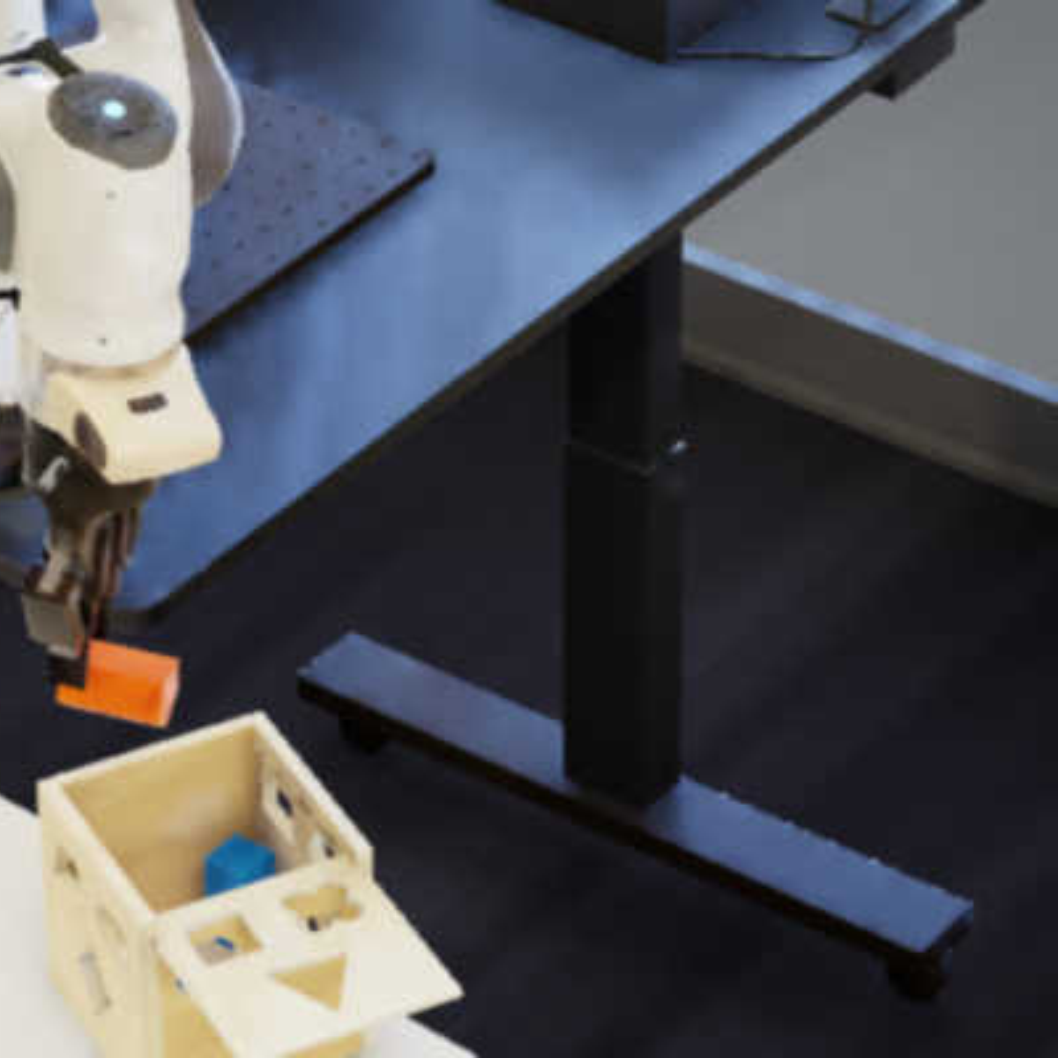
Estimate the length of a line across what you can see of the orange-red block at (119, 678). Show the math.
Physical span ≈ 3.9 cm
Opposite edges: (111, 716), (127, 648)
Span in the image = sqrt((127 - 111)^2 + (716 - 648)^2) = 70 px
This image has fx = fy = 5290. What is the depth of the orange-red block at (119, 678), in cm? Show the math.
Depth = focal length * physical span / span in the image = 5290 * 3.9 / 70 = 294.7 cm
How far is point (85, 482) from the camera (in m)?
2.795
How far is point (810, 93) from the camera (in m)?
3.510
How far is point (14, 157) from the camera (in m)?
2.729
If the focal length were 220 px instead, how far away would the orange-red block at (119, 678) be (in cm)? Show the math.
Depth = focal length * physical span / span in the image = 220 * 3.9 / 70 = 12.3 cm
